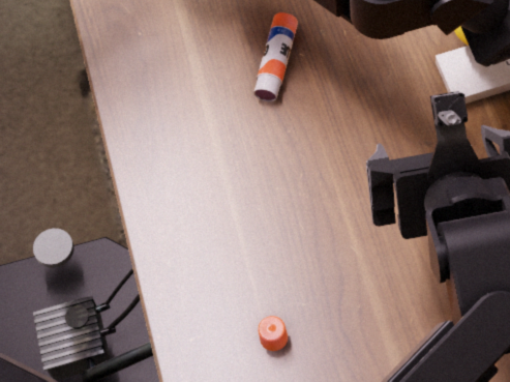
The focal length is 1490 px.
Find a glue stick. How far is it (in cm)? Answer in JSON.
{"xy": [286, 30], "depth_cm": 157.5}
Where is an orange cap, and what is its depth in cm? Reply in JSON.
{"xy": [276, 327], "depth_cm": 141.2}
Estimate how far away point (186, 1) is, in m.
1.631
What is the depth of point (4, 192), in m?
2.517
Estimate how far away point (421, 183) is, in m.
1.277
